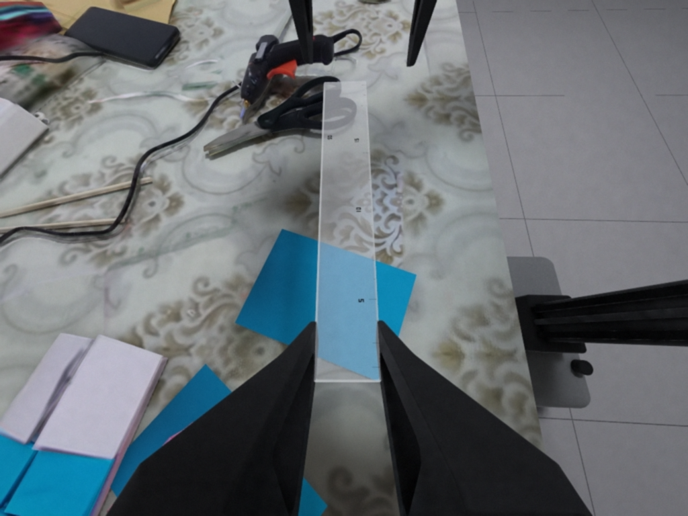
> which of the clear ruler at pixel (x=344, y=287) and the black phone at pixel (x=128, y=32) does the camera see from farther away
the black phone
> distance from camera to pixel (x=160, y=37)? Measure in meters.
0.347 m
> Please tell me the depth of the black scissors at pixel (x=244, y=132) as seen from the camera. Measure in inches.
11.0 in
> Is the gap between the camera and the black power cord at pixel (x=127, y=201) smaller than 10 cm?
no
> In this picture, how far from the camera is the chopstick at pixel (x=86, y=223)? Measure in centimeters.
25.4 cm
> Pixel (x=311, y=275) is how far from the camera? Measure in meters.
0.228 m
